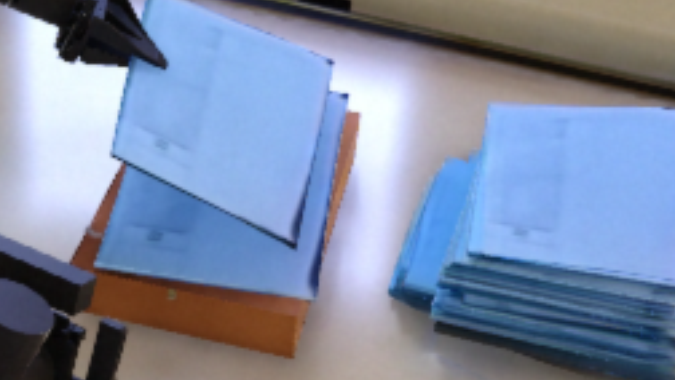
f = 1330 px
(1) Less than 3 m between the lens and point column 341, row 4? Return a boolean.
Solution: True
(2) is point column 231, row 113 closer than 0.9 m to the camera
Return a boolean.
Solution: False
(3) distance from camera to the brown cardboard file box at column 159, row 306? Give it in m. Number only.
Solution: 1.24
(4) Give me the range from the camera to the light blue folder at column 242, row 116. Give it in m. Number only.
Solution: 1.28
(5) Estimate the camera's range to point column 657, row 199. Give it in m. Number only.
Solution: 1.30
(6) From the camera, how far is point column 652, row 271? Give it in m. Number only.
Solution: 1.21
